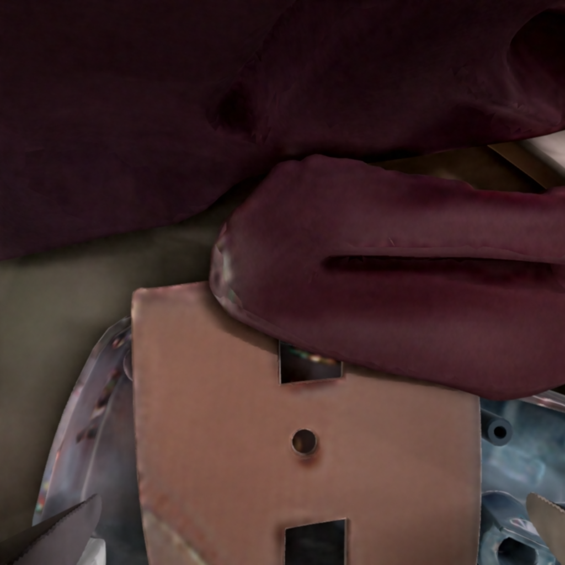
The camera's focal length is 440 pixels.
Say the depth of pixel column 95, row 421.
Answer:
4.5 inches
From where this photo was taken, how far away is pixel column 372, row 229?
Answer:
3.2 inches
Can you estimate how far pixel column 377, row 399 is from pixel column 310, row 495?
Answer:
0.9 inches
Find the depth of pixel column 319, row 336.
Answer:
3.4 inches
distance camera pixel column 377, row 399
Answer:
3.6 inches
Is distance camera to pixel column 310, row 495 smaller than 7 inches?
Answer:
Yes
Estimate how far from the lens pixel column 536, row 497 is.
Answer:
3.3 inches
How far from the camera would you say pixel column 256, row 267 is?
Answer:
3.4 inches
